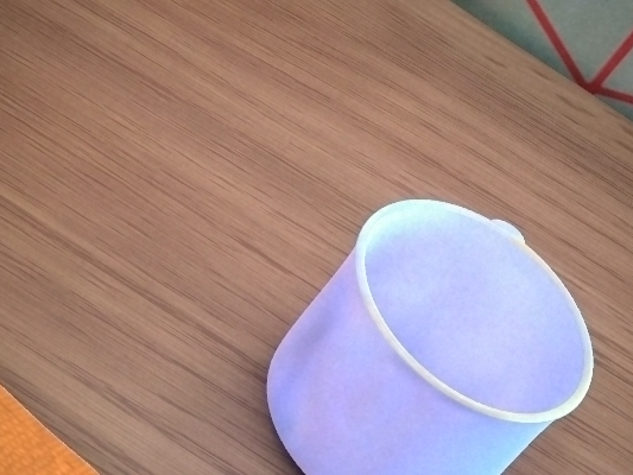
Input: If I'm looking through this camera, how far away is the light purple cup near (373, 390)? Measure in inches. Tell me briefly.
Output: About 20.5 inches.
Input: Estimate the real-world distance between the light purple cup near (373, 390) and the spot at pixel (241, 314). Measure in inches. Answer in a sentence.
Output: That's roughly 2.1 inches.
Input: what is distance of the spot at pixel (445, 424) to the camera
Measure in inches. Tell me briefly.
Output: Roughly 20.4 inches from the viewpoint.
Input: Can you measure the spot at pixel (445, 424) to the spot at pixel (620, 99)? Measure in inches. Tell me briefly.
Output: Approximately 7.4 inches.
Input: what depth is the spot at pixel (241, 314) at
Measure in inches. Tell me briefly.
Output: 22.3 inches or so.
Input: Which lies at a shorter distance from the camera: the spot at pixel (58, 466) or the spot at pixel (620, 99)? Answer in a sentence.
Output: The closer one is the spot at pixel (58, 466).
